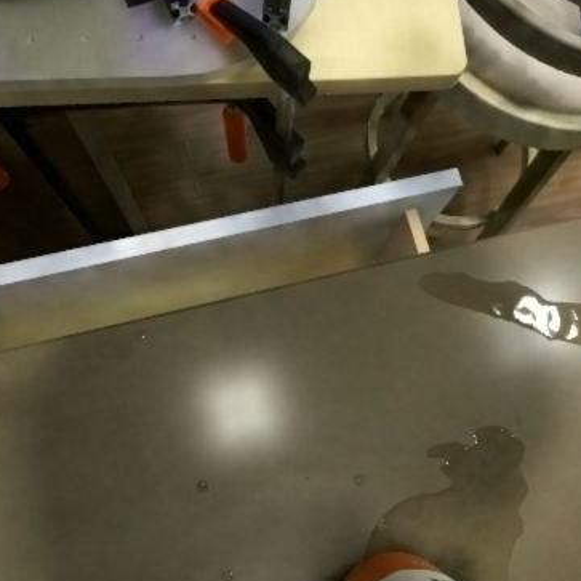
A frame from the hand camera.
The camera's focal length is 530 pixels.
Find the distance between the surface at column 199, row 276 and the camera. Reply in plain English.
Answer:
Estimated at 580 millimetres.
Which one is more in the foreground, the surface at column 159, row 344 or the surface at column 362, row 101? Reply in plain English.
Answer:
I'd say the surface at column 159, row 344.
distance from camera to the surface at column 160, row 215? Reply in plain English.
Answer:
Approximately 1269 millimetres.
